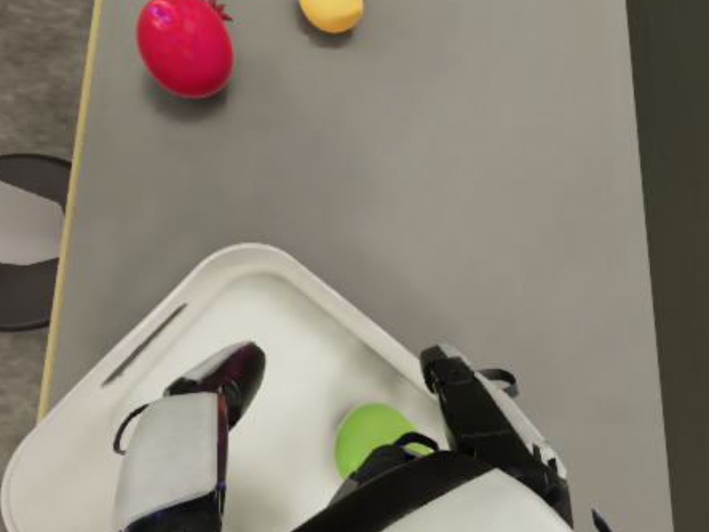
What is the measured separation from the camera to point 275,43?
1.024ft

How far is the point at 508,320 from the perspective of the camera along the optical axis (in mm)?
336

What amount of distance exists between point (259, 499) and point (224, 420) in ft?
0.750

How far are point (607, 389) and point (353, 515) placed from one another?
406 mm

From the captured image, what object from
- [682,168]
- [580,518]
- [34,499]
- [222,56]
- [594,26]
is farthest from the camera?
[682,168]

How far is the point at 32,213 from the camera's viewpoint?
0.647 m

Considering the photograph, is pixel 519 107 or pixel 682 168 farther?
pixel 682 168

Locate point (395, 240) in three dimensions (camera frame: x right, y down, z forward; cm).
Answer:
(4.2, -2.7, 31.9)

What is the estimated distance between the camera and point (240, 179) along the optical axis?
0.965 feet

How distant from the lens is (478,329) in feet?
1.077

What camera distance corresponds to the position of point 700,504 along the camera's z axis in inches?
33.08

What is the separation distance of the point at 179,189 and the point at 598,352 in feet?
1.540

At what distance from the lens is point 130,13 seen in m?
0.287

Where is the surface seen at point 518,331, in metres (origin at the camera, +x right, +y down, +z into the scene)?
(0.175, 0.069, 0.337)

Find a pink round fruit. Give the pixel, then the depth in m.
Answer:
(205, 55), 0.239 m

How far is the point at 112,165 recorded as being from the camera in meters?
0.274

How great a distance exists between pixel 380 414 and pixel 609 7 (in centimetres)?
57.1

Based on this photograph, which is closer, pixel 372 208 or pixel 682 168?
pixel 372 208
